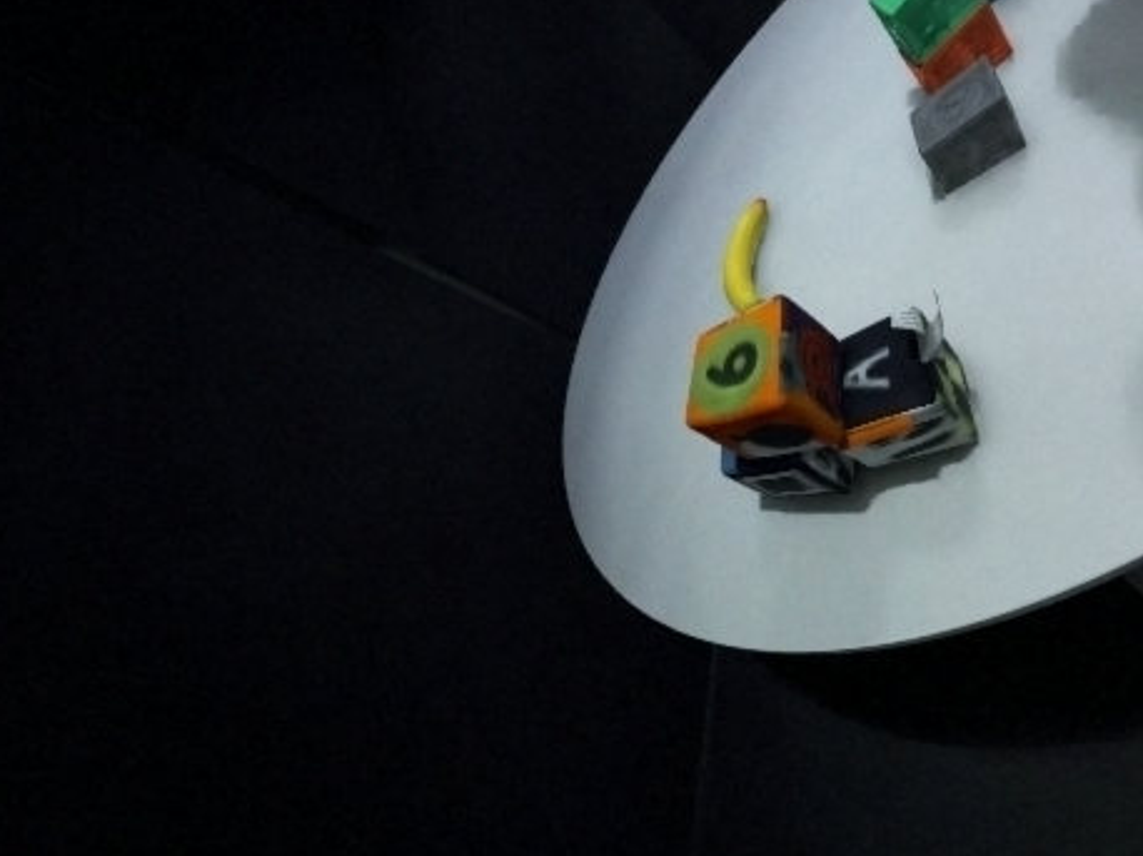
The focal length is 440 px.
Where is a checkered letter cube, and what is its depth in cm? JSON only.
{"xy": [882, 418], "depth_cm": 27.7}
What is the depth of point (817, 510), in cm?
38.0
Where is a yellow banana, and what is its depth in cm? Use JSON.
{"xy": [737, 253], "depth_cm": 54.5}
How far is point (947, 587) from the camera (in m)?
0.287
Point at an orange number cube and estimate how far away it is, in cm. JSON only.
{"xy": [759, 405], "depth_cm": 25.7}
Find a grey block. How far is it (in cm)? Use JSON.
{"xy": [954, 145], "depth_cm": 34.4}
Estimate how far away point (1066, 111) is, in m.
0.323
